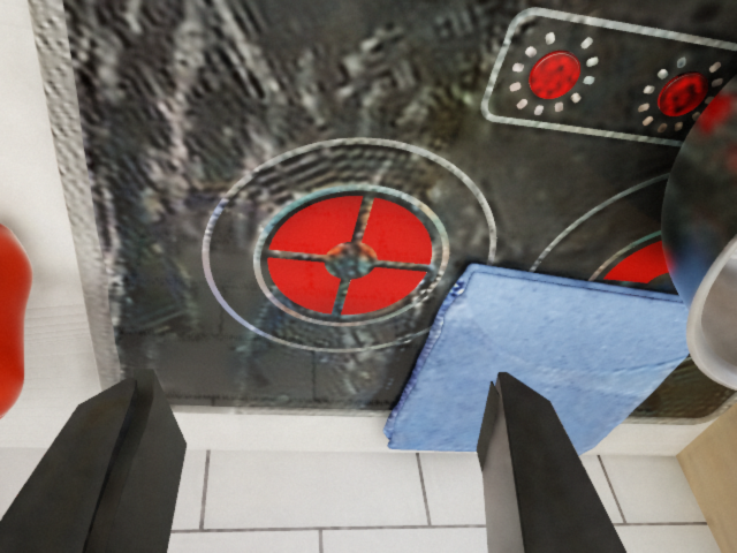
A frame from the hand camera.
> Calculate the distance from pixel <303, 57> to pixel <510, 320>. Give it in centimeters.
11.6 cm
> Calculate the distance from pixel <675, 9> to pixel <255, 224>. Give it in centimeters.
11.9 cm
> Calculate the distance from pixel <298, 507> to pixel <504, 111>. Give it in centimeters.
18.8 cm
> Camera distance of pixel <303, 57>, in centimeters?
13.9 cm
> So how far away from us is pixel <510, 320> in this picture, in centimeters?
20.9 cm
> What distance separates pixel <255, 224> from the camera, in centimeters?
17.3 cm
